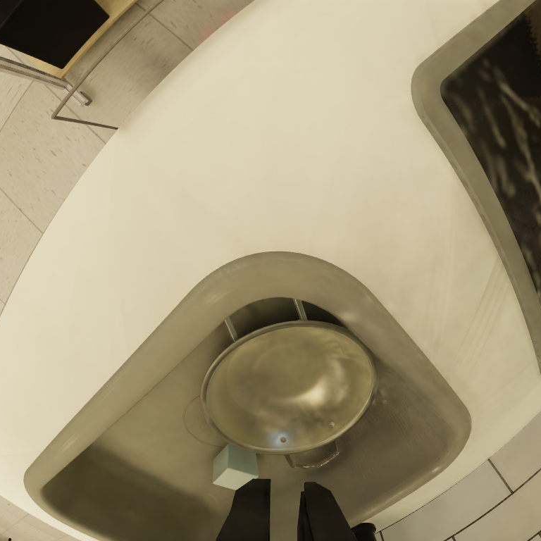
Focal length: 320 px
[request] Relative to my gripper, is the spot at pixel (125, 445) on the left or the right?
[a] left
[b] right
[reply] [a] left
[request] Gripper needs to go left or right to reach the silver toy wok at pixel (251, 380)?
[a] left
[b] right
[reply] [a] left
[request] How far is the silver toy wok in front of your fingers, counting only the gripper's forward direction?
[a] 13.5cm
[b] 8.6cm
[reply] [b] 8.6cm
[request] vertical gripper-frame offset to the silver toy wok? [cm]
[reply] Up 0.7cm
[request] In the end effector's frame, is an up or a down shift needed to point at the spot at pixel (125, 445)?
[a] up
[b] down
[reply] [b] down
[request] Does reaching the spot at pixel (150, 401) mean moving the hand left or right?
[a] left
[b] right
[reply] [a] left
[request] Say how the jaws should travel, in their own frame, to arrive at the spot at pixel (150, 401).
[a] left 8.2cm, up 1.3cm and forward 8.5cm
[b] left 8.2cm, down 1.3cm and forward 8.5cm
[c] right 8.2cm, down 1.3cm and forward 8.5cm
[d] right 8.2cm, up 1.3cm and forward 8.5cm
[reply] [b] left 8.2cm, down 1.3cm and forward 8.5cm
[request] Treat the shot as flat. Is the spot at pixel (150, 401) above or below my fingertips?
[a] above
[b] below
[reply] [a] above
